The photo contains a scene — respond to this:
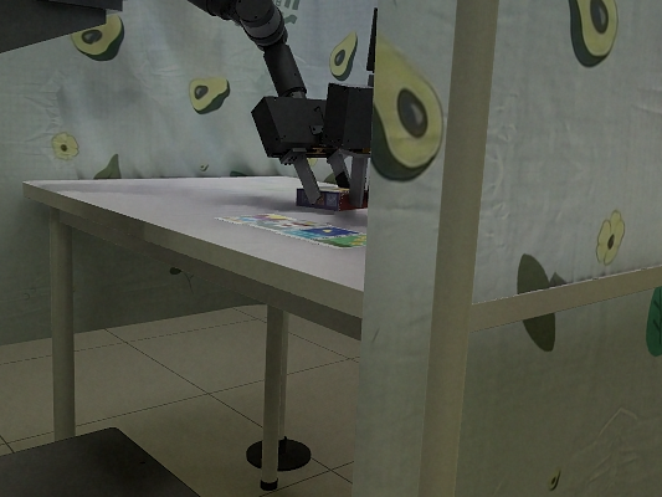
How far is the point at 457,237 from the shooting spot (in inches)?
17.25

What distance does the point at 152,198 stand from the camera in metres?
1.143

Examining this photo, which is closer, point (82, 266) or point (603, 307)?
point (603, 307)

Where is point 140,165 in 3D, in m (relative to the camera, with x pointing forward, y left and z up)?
(1.420, 0.376, 0.164)

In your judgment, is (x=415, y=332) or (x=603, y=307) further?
(x=603, y=307)

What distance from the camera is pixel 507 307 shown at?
0.617 meters

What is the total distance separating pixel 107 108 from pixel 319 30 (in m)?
0.482

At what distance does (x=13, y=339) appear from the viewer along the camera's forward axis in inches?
52.12

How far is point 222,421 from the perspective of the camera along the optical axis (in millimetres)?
2061

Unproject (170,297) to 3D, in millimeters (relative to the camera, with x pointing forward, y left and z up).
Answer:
(1521, 340, -104)

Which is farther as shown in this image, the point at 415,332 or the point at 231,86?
the point at 231,86

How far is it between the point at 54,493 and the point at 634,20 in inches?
37.86

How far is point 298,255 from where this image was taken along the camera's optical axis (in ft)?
2.459

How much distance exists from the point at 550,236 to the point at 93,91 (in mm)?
977

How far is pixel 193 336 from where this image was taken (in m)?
2.817

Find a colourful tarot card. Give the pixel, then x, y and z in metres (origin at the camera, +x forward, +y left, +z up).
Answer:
(260, 218), at (0.984, 0.097, 0.042)

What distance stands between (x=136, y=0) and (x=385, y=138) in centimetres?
101.3

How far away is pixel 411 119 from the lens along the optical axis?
1.666 feet
